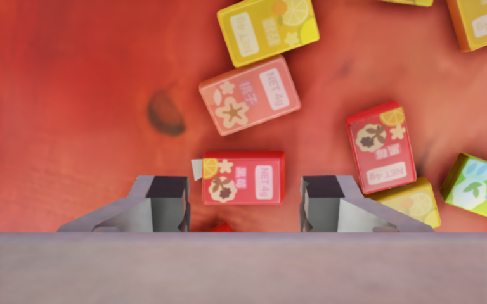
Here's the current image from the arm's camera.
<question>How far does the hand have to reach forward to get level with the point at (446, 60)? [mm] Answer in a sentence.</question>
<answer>The gripper's remaining advance to be level with the point at (446, 60) is 11mm.</answer>
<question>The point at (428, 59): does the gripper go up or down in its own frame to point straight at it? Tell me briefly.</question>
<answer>It's up in the gripper's frame.</answer>
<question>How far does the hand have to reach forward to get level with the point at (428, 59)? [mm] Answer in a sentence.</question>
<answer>The gripper's remaining advance to be level with the point at (428, 59) is 11mm.</answer>
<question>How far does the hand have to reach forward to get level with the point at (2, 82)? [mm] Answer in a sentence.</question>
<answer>The gripper's remaining advance to be level with the point at (2, 82) is 11mm.</answer>
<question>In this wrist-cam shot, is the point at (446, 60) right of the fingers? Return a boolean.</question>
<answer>True</answer>
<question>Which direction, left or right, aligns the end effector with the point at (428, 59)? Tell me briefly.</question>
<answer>Measured against the claw, the point at (428, 59) lies right.</answer>
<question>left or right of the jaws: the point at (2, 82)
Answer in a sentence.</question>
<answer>To reach the point at (2, 82), the hand has to go left.</answer>
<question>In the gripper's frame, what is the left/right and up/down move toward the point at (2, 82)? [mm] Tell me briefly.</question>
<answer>It's 73mm left and 32mm up.</answer>
